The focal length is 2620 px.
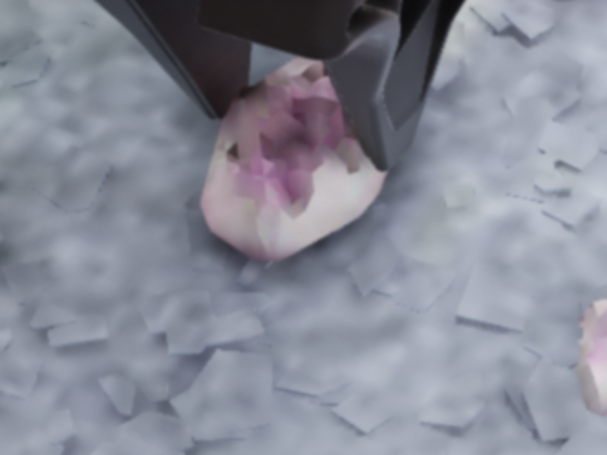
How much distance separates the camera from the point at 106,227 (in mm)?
475

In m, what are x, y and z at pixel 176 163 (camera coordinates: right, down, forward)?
(-0.023, -0.012, 0.482)

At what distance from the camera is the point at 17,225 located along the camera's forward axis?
0.477m

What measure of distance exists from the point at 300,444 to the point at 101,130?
0.082m

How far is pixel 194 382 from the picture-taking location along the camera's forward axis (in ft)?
1.468

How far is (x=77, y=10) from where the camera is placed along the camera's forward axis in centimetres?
51.0

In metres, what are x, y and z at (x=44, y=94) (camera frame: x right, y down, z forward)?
(-0.049, -0.025, 0.497)

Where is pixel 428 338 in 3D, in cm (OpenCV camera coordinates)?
(2.2, 1.9, 45.2)

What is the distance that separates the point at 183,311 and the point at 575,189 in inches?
2.93

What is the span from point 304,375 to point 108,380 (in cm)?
3.4

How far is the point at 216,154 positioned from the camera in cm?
47.3

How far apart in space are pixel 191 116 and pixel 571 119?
71 millimetres

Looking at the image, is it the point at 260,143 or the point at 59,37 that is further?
the point at 59,37

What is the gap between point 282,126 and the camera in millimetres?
462

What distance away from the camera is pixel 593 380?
0.435 metres

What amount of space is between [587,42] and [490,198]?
42mm

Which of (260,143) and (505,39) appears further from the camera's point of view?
(505,39)

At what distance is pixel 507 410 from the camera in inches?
17.39

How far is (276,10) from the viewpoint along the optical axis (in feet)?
1.152

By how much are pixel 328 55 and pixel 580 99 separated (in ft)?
0.455
